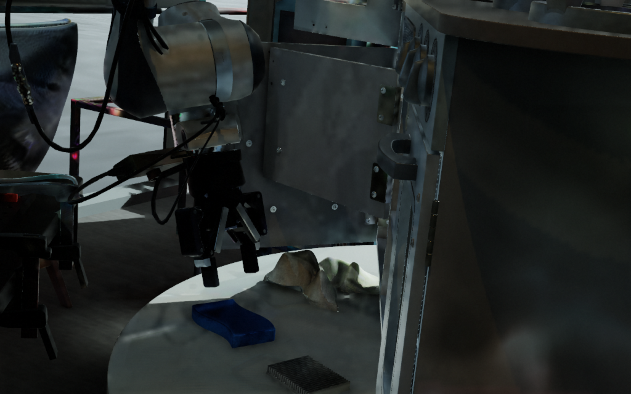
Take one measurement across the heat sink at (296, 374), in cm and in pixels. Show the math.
Real size ≈ 8.4 cm
Edges: (267, 374), (339, 374)
Size in pixels = 339 − 267 = 72 px
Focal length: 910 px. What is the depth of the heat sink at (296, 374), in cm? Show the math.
Depth = focal length × real size / size in pixels = 910 × 8.4 / 72 = 106.2 cm
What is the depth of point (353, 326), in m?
1.230
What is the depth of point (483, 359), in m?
0.630
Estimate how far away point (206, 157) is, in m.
1.123
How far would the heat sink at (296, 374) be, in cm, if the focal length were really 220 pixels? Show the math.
Depth = focal length × real size / size in pixels = 220 × 8.4 / 72 = 25.7 cm
